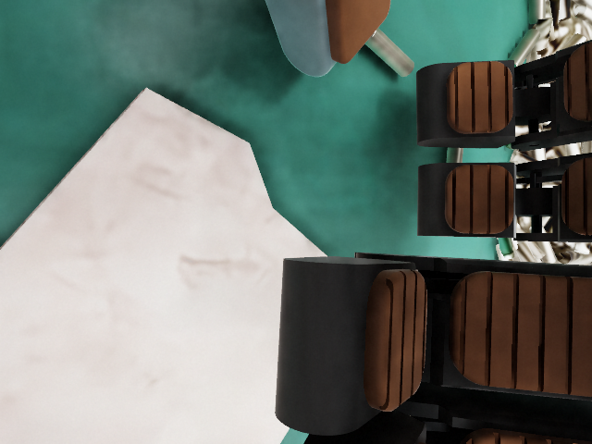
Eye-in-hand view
The camera is separated from the spot at (433, 203) by 104 millimetres.
Seen from the camera, the spot at (118, 290) lies at a depth of 81 millimetres.
Seen from the camera, the silver metal cylinder at pixel (379, 43) lies at a depth of 103 millimetres.
The spot at (539, 432) has a depth from the camera of 60 millimetres.
